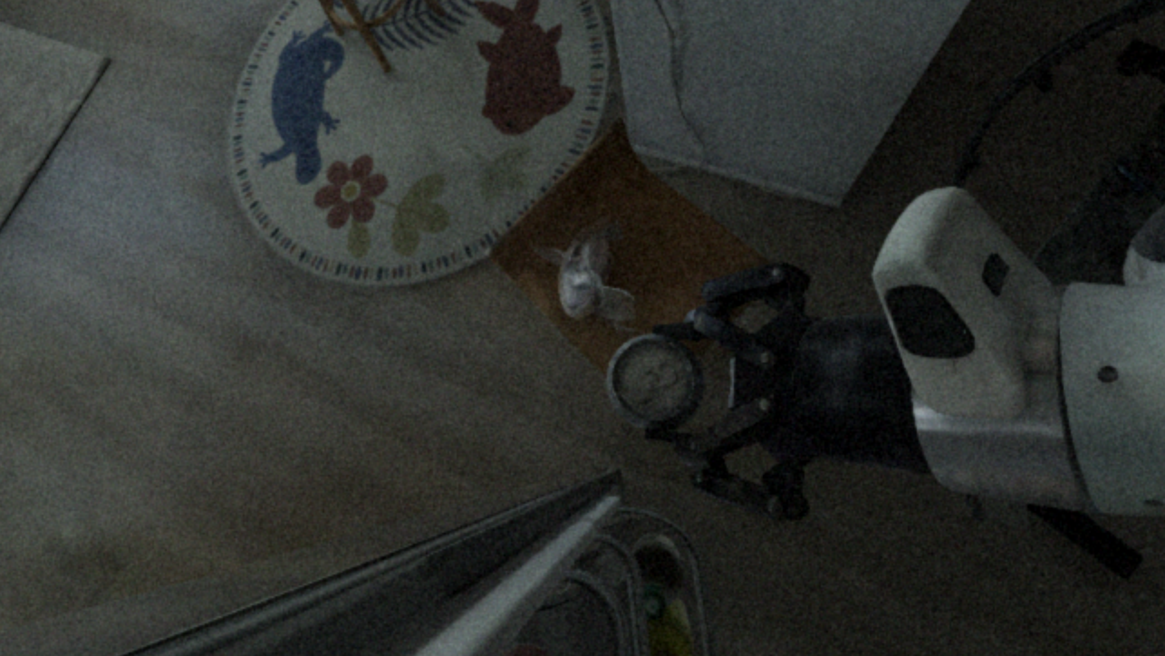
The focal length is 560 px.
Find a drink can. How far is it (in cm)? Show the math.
Location: (640, 390)
Endpoints: (607, 378), (704, 385)
Apparent span = √((704 − 607)² + (385 − 378)²) = 97 px
Real span ≈ 6.4 cm
Depth = focal length × real span ÷ apparent span = 560 × 6.4 ÷ 97 = 36.9 cm
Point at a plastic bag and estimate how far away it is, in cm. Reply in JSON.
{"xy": [577, 276], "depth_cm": 84.9}
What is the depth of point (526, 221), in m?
1.008
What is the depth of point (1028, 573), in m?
1.254
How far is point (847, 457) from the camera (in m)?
0.268
